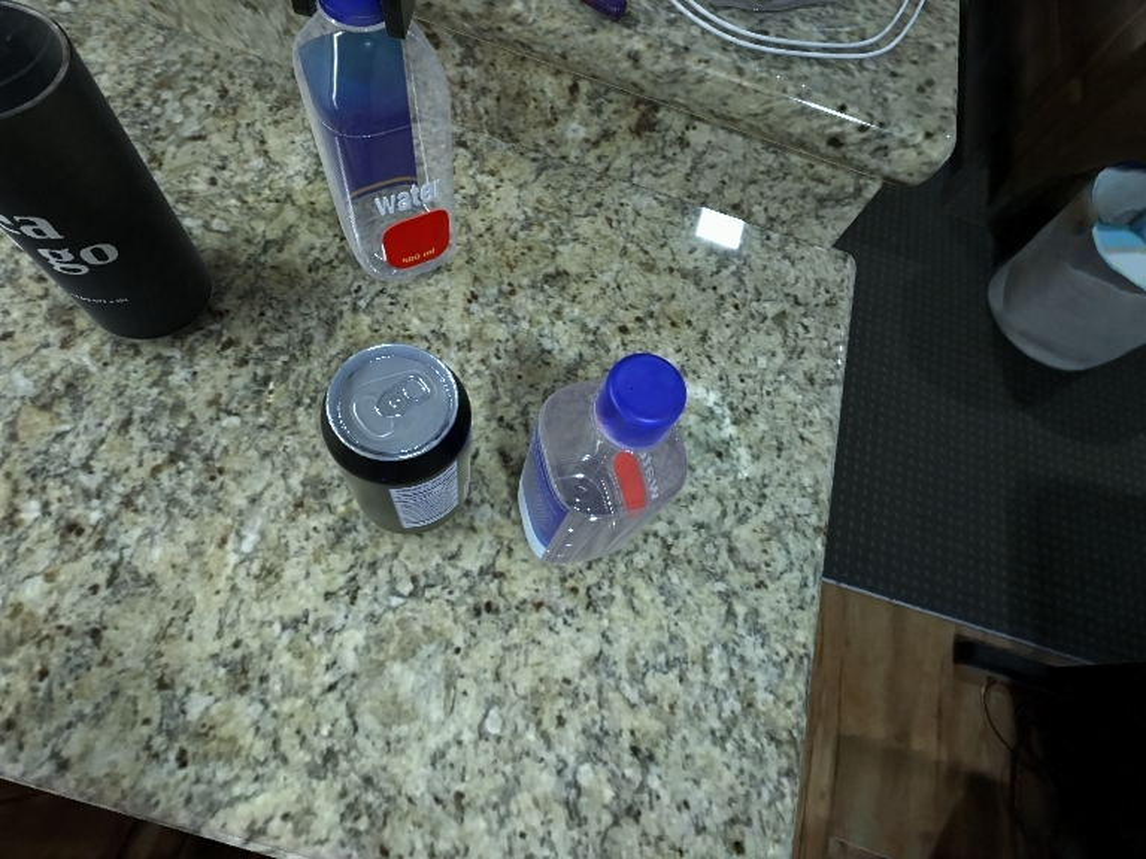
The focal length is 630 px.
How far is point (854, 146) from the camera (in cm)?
41.1
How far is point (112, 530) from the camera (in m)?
0.345
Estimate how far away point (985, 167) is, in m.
1.712
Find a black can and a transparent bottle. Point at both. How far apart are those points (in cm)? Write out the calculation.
Black can: pixel (391, 457), depth ≈ 25.8 cm
Transparent bottle: pixel (397, 124), depth ≈ 27.8 cm
Gap in the image plane ≈ 14.6 cm
Depth gap = 27.8 - 25.8 = 2.0 cm
Straight-line distance = √(gap in the image plane² + depth gap²) = √(14.6² + 2.0²) = 14.7 cm
